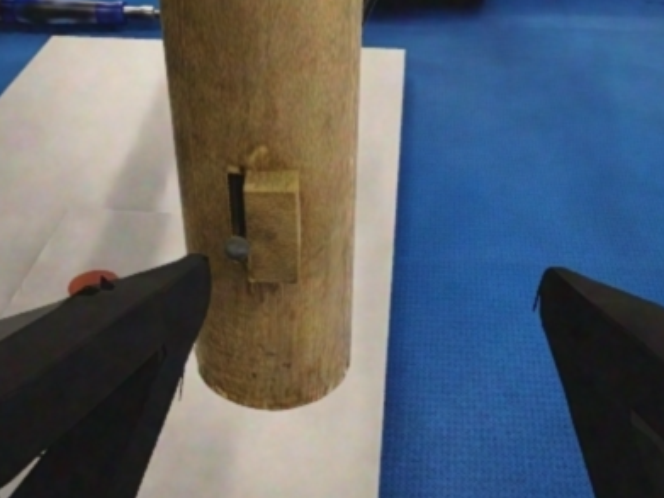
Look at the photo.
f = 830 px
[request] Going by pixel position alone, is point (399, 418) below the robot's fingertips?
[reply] yes
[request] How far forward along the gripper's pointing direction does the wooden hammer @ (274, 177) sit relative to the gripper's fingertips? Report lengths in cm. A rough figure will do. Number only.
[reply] 2
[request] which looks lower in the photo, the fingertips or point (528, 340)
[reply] point (528, 340)
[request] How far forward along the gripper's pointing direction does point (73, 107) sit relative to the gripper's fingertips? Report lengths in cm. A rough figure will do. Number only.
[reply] 28
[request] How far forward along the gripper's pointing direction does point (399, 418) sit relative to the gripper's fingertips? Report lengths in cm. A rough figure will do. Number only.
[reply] 8
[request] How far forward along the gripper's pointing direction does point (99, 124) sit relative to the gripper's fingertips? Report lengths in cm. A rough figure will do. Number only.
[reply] 26
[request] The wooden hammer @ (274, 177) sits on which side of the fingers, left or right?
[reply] left
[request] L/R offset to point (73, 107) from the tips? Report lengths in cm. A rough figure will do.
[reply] left by 17
